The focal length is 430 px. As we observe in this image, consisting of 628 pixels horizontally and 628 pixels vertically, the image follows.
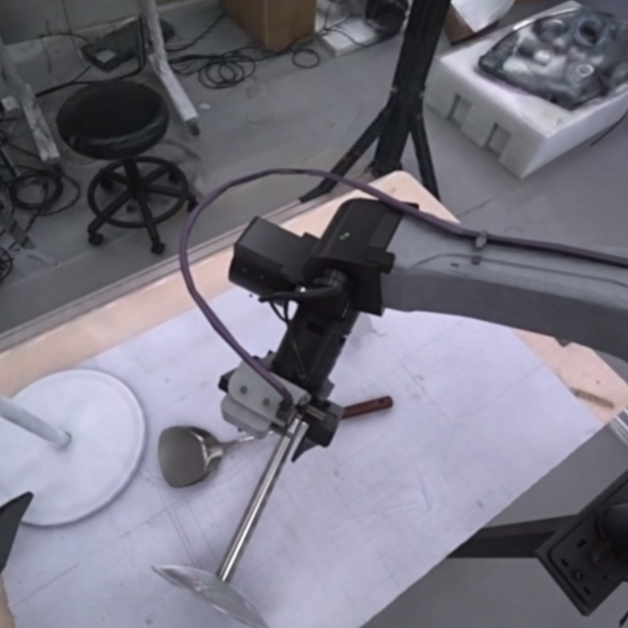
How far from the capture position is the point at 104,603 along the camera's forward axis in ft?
1.566

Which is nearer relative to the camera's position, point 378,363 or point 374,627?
point 378,363

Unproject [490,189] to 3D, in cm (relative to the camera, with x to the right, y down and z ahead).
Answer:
(72.3, -50.9, 182.5)

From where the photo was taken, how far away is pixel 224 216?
1637 mm

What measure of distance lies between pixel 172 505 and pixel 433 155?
5.863 ft

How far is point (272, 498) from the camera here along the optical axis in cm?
55.4

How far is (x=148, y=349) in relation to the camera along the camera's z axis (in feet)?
2.126

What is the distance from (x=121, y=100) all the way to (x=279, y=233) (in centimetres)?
113.8

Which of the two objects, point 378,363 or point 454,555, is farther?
point 454,555

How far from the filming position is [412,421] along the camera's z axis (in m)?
0.625

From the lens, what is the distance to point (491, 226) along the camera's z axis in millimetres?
1721

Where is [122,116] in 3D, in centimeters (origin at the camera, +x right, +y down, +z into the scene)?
(-53.6, -55.1, 120.7)

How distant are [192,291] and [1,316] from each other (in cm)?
140.6

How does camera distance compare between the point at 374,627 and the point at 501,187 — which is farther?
the point at 501,187

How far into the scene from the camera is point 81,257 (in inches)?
58.67

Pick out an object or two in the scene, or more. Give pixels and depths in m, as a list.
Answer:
- silver spatula (180, 467): 0.544 m
- white stand (88, 422): 0.572 m
- black stool (125, 110): 1.218 m
- metal stand (217, 597): 0.384 m

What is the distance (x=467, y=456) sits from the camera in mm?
605

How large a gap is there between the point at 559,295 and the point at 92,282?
1.492 meters
